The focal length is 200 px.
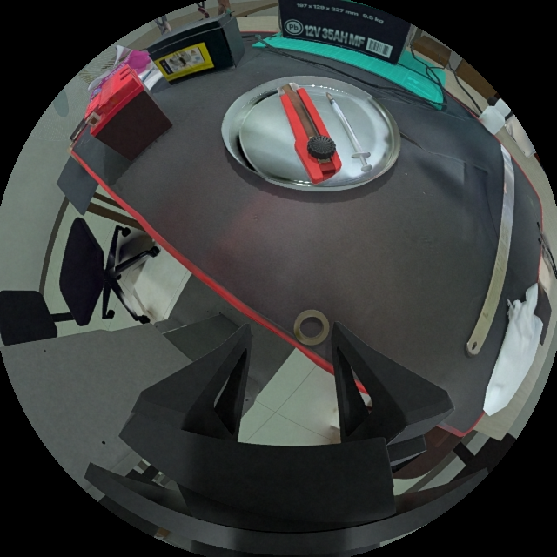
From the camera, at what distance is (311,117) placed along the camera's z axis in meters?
0.130

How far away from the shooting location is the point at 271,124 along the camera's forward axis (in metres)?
0.143

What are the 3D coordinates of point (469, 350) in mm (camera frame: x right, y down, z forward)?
(177, 67, 113)

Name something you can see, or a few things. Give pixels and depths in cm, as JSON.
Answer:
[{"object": "red battery", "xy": [118, 123], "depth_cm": 10.6}, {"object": "red utility knife", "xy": [317, 147], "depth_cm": 12.0}, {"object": "small black battery", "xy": [212, 63], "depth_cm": 14.1}, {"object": "metal ruler", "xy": [477, 336], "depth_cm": 11.3}, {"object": "syringe", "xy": [352, 136], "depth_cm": 12.7}]

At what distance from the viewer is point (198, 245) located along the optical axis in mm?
147

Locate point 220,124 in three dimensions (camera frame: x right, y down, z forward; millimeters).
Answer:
(-58, -154, 151)

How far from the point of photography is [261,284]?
0.462 ft

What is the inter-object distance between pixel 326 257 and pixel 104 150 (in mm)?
363

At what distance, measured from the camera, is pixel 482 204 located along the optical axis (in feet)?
0.391

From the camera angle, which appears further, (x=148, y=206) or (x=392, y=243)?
(x=148, y=206)

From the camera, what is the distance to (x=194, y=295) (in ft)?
2.436

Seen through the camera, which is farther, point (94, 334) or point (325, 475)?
point (94, 334)

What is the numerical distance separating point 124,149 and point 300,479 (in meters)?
0.281

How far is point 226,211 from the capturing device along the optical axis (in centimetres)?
14.6

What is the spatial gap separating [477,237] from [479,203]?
0.042m

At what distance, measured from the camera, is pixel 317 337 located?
0.130m

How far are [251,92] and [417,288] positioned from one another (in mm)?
241

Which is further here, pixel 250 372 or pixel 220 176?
pixel 250 372
